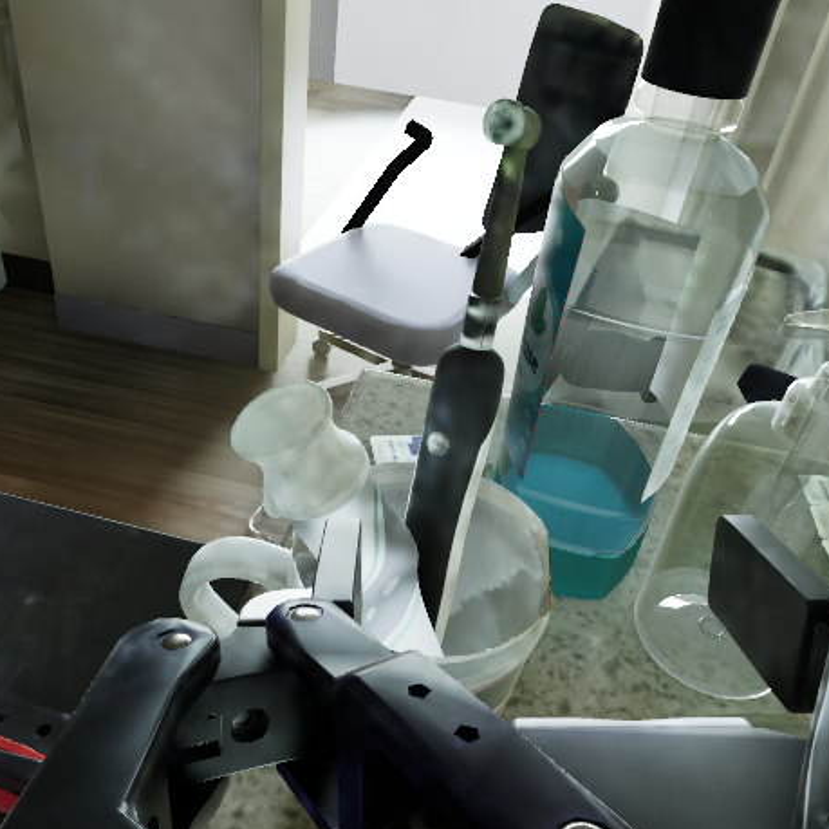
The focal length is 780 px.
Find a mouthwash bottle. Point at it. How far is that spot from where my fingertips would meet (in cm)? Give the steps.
Where the fingertips would meet: at (535, 542), depth ≈ 17.2 cm
Mouthwash bottle: at (598, 416), depth ≈ 34.6 cm
Forward = object depth − fingertip depth = 34.6 − 17.2 = 17.4 cm
Right of the fingertips ≈ 6.0 cm
Down from the fingertips ≈ -3.1 cm
Distance = √(forward² + right² + down²) = √(17.4² + 6.0² + (-3.1)²) = 18.7 cm
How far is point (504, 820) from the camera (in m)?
0.073
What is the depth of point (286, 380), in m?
2.014
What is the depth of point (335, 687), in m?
0.099
